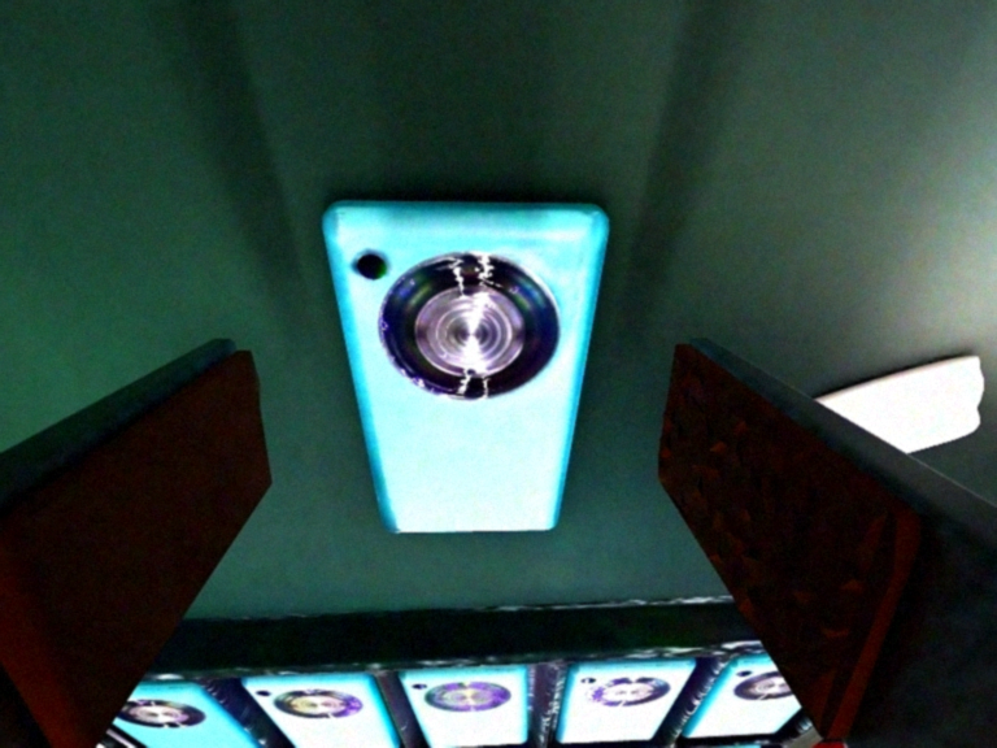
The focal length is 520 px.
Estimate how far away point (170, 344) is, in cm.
12.1
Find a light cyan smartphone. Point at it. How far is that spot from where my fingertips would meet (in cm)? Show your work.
Where the fingertips would meet: pixel (466, 415), depth ≈ 8.8 cm
Light cyan smartphone: pixel (471, 414), depth ≈ 12.9 cm
Forward = object depth - fingertip depth = 12.9 - 8.8 = 4.1 cm
Right of the fingertips ≈ -0.1 cm
Down from the fingertips ≈ 0.3 cm
Straight-line distance = sqrt(forward^2 + right^2 + down^2) = sqrt(4.1^2 + (-0.1)^2 + 0.3^2) = 4.1 cm
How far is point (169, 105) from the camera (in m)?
0.089
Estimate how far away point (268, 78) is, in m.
0.087
